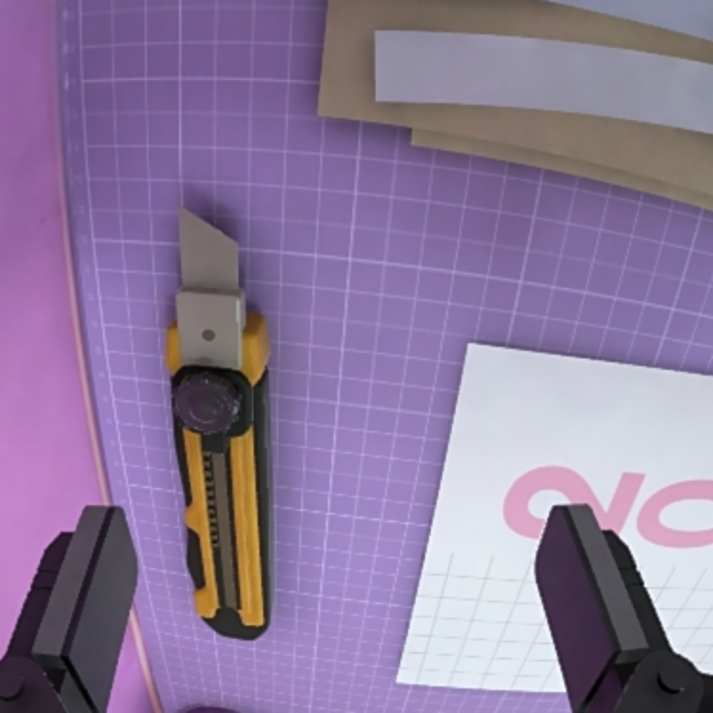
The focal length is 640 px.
Depth-wise, which is further back, pixel (23,290) or pixel (69,326)?
Answer: pixel (69,326)
Would pixel (25,548) be farther from the viewpoint than pixel (384,542)?
Answer: no
If I'm looking through this camera, how far away is pixel (349,334)? Use mm.
Answer: about 195 millimetres
